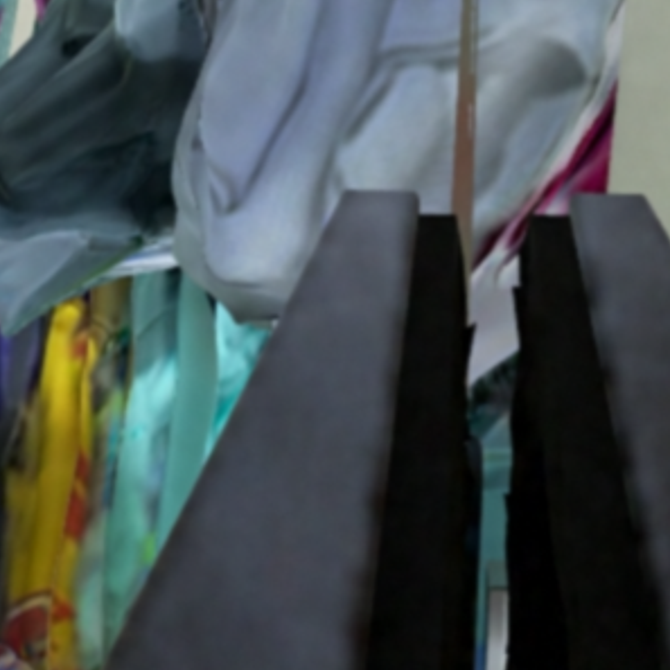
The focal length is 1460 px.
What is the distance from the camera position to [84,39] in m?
0.637

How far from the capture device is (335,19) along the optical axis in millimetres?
358

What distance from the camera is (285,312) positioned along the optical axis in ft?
0.195

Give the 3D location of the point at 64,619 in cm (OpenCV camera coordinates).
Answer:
(-10.7, 11.3, 58.2)

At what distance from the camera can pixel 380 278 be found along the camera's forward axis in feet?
0.207

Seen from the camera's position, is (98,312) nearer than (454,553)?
No

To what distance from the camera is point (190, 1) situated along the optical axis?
0.551 meters

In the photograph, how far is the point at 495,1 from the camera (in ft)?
1.092

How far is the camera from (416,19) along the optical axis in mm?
347

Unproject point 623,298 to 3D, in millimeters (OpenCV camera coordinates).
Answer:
(12, -2, 60)

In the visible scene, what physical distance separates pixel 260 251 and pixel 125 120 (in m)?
0.204

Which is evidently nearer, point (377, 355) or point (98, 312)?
point (377, 355)

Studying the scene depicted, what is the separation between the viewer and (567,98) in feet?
1.164

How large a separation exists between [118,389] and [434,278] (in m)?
0.571

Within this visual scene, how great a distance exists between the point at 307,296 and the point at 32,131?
0.529m

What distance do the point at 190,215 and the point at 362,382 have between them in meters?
0.411

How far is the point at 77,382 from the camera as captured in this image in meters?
0.636

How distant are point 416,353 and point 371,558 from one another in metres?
0.017

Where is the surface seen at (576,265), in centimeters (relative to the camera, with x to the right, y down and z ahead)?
(1.1, -0.3, 6.7)
